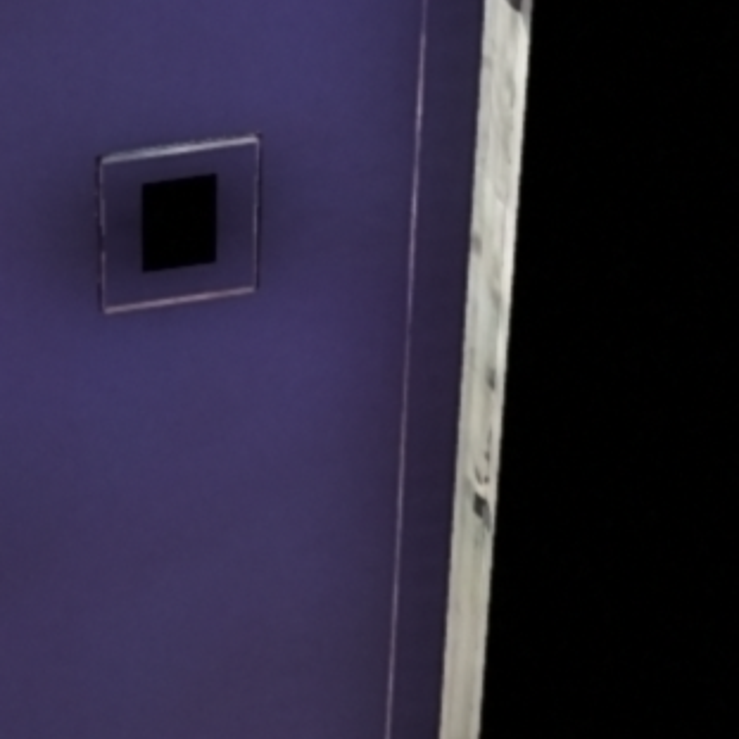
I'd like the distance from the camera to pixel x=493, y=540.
Close to 3.25 metres.
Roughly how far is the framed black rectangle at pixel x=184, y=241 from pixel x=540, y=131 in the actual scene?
approx 0.20 metres
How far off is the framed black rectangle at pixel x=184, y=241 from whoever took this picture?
It's 3.07 metres away.
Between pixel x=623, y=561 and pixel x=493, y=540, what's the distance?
Straight line: 0.08 metres.
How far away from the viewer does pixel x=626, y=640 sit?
Maybe 3.35 metres.
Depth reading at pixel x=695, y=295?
Its depth is about 3.10 metres.
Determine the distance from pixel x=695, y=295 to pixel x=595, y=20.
0.24 metres
